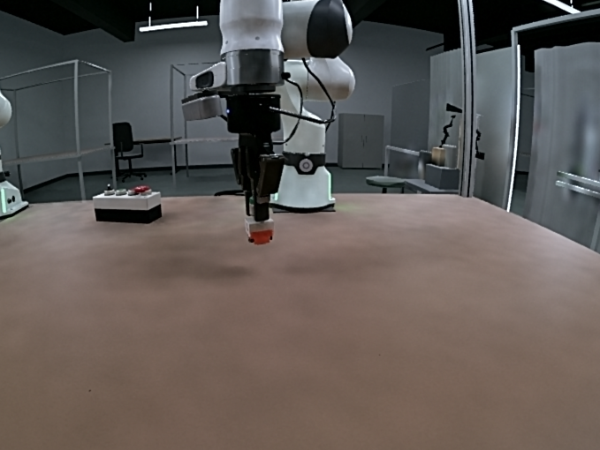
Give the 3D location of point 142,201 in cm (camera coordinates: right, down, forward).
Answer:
(-37.9, -5.7, 77.4)

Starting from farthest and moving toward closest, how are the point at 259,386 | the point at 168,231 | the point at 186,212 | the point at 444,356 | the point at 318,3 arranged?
1. the point at 186,212
2. the point at 168,231
3. the point at 318,3
4. the point at 444,356
5. the point at 259,386

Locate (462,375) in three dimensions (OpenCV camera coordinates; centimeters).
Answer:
(16.5, 15.2, 30.1)

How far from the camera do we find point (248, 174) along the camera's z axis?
465 millimetres

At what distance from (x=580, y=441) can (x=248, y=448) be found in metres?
0.287

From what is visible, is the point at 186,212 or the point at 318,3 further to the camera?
the point at 186,212

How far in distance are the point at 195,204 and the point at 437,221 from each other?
0.681m

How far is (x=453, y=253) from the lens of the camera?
2.057 ft

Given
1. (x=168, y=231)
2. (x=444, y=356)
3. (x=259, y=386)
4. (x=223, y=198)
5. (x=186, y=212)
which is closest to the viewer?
(x=259, y=386)

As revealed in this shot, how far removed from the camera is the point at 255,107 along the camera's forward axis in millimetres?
423

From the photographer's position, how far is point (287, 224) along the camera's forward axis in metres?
0.800

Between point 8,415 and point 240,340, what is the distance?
266 millimetres

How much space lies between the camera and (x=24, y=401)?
0.225m

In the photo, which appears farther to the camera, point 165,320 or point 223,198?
point 223,198

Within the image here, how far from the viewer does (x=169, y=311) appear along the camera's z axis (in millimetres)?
417

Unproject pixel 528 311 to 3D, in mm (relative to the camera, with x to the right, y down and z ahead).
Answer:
(327, 122, 408)

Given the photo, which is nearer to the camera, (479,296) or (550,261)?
(479,296)

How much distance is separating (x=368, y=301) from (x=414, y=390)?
0.591 ft

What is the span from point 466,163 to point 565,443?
1088 mm

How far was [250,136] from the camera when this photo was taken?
0.455 meters

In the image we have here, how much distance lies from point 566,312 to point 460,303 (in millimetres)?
175

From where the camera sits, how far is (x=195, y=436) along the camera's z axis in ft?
0.760

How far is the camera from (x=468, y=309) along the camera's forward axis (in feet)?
1.400
